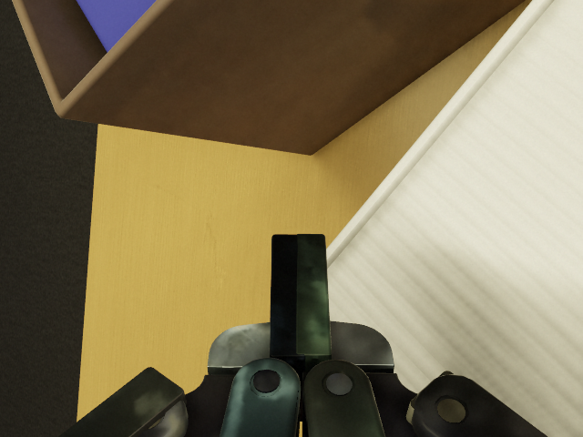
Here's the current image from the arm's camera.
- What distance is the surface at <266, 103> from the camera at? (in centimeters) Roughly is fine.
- ~39 centimeters
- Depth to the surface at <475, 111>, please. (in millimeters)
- ~169 millimeters
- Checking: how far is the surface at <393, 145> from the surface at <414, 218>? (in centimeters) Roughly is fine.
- ~31 centimeters
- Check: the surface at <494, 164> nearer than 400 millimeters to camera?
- Yes
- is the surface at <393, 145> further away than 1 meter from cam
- No
